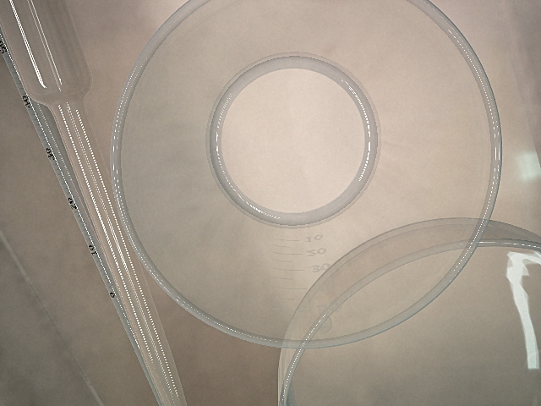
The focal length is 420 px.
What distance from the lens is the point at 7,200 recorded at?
0.107 metres

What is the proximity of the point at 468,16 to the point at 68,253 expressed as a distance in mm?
114

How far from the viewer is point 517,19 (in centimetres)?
9.7

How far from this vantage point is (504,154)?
10.2 cm

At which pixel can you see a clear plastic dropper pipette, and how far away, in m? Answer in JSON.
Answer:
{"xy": [60, 63], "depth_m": 0.087}

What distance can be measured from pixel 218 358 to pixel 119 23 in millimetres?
89

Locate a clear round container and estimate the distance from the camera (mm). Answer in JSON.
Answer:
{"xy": [226, 116], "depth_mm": 100}

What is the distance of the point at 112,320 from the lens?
0.114m

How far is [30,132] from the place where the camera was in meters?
0.103

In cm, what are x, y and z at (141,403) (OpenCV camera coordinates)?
(-3.7, 5.7, 12.0)

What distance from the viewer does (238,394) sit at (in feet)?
0.390

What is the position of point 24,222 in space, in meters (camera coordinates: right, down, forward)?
(-0.064, 0.005, 0.109)

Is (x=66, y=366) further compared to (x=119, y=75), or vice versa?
(x=66, y=366)

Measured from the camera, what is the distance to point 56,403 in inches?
4.85

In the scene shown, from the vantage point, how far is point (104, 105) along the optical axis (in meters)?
0.101

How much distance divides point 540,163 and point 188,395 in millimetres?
111

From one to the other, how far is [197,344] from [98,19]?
86mm
